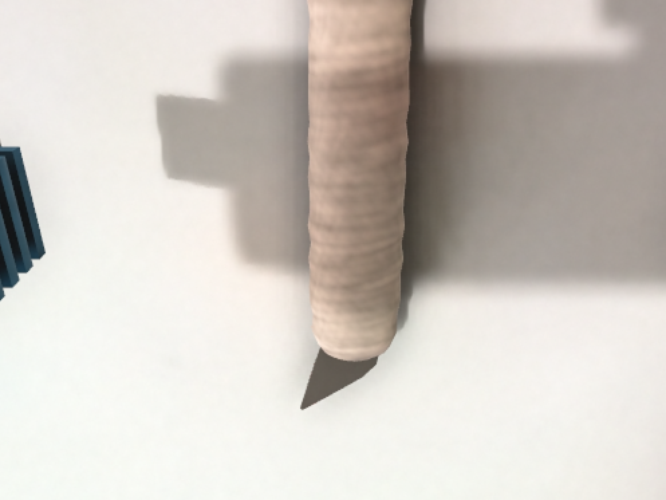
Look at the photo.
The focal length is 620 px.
Question: Along the viewing direction, how far away is the spot at pixel [381, 248]?
A: 0.12 meters
B: 1.00 meters
C: 0.49 meters
D: 0.24 meters
Answer: A

Question: For this image, determine the depth of the wrapped trimming knife at [374, 67].
A: 0.22 meters
B: 0.05 meters
C: 0.10 meters
Answer: C

Question: What's the camera depth reading for the spot at pixel [393, 272]?
A: 0.02 meters
B: 0.03 meters
C: 0.12 meters
D: 0.07 meters
Answer: C

Question: I'd like the distance from the camera to the spot at pixel [327, 307].
A: 0.13 meters
B: 0.20 meters
Answer: A

Question: From where this photo was taken, how far away is the spot at pixel [347, 272]?
A: 0.12 meters
B: 0.20 meters
C: 0.07 meters
Answer: A

Question: How far away does the spot at pixel [314, 205] sit from the point where this was shot?
A: 0.03 meters
B: 0.22 meters
C: 0.12 meters
D: 0.06 meters
Answer: C

